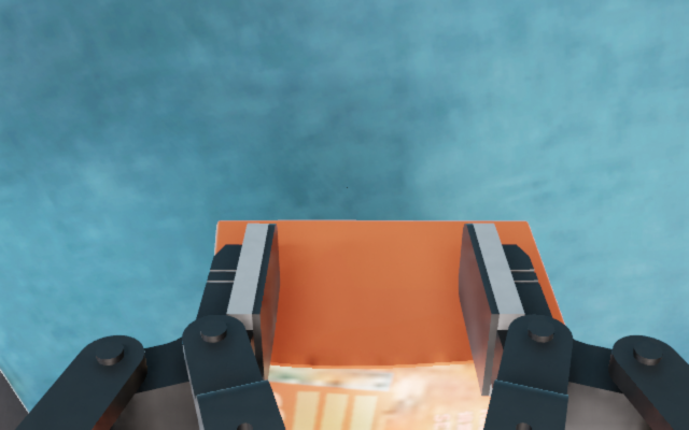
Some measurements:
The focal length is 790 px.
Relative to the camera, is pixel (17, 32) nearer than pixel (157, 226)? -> yes
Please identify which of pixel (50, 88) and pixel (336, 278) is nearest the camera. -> pixel (336, 278)
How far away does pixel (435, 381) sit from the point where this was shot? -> approx. 18.4 centimeters
